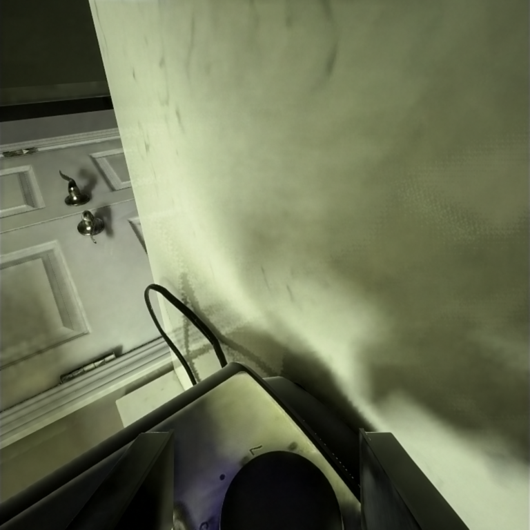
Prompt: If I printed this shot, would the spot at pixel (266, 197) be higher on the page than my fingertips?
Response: Yes.

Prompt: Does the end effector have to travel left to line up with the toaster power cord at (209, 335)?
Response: yes

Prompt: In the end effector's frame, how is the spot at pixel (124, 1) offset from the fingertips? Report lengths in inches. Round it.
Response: Move the gripper 3 inches to the left, 7 inches up and 3 inches forward.

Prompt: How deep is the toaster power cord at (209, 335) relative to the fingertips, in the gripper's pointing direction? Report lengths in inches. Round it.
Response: Approx. 6 inches.

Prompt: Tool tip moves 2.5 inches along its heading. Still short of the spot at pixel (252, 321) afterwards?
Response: yes

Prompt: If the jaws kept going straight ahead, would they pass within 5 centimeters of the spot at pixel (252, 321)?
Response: yes

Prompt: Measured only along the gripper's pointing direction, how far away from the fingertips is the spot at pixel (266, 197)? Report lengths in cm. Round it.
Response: 3 centimeters from the fingertips.

